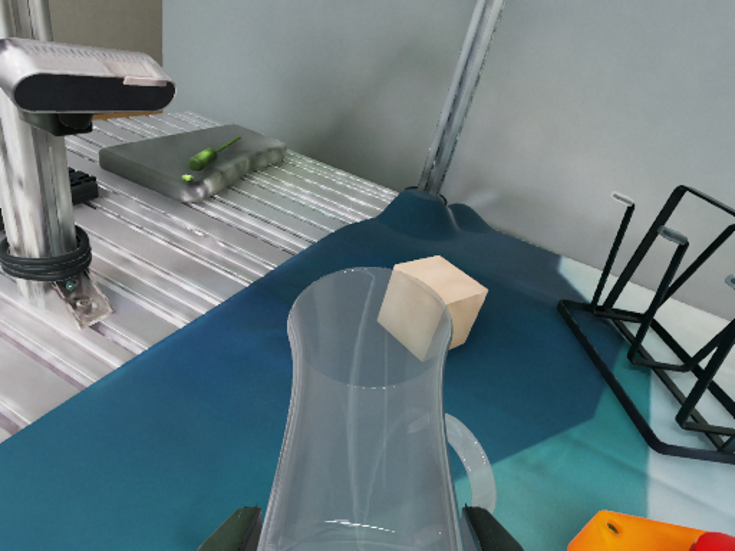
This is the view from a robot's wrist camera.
How far do the fingertips need to slide left or right to match up with the black cup rack near (721, 457)?
(A) 279 mm left
(B) 279 mm right
=> B
